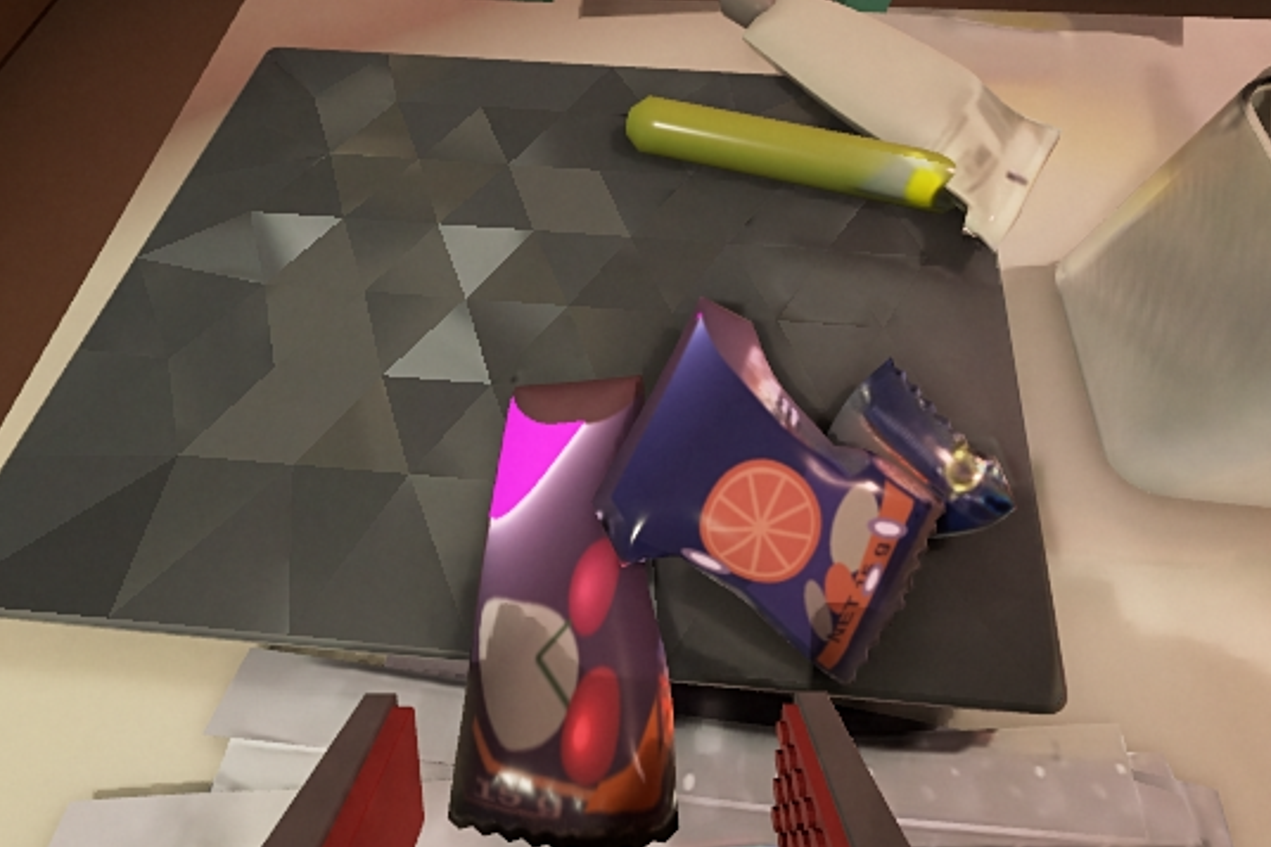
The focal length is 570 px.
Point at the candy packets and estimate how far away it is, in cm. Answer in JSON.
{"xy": [814, 577], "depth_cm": 11.9}
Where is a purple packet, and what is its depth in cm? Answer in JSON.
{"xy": [553, 646], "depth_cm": 11.3}
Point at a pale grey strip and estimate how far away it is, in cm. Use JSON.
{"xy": [930, 762], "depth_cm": 14.5}
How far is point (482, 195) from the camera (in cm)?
18.3
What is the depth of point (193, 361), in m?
0.16
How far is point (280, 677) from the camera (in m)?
0.15
